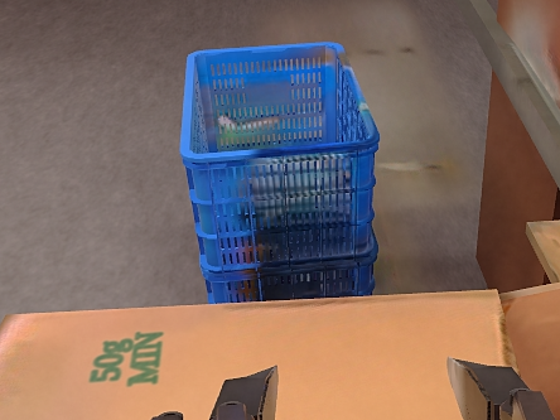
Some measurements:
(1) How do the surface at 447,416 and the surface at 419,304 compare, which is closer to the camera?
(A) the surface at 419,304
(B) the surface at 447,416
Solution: (B) the surface at 447,416
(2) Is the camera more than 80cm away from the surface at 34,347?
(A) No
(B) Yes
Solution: (A) No
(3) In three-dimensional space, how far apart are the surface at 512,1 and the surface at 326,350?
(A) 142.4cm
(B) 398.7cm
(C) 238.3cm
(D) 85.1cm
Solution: (A) 142.4cm
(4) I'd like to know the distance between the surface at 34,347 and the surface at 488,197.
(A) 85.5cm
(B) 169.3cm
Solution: (B) 169.3cm
